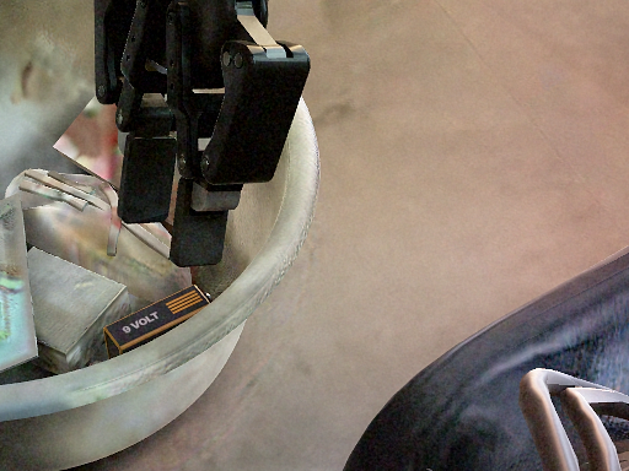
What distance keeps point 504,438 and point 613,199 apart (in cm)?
31.6

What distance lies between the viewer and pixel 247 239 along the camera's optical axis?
846 mm

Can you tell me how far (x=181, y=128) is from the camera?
73.8cm

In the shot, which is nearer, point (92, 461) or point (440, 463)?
point (440, 463)

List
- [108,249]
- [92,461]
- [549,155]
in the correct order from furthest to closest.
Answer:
[549,155] → [108,249] → [92,461]

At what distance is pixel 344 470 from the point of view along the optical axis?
62.4cm

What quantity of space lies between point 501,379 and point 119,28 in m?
0.275

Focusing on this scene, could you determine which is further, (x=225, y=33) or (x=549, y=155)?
(x=549, y=155)

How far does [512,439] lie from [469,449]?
1.5 centimetres

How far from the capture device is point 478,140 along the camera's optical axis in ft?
3.034

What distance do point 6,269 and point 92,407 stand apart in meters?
0.125

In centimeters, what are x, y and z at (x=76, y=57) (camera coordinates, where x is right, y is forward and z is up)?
(-11.2, 89.3, 8.4)

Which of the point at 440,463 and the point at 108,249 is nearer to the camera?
the point at 440,463

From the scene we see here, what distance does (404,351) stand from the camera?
2.720 feet

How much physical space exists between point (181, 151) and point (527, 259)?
0.201 meters

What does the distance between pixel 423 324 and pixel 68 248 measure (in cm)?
16.6

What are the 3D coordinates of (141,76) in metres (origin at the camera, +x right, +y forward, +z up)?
(-0.070, 0.768, 0.065)

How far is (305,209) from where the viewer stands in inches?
29.87

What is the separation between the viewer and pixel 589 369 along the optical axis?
0.630 metres

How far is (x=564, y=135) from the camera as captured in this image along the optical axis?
924 mm

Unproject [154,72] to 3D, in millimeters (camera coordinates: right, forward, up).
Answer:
(-65, 769, 66)

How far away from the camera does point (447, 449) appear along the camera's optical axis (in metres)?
0.597

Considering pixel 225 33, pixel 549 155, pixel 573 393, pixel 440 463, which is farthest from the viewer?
pixel 549 155
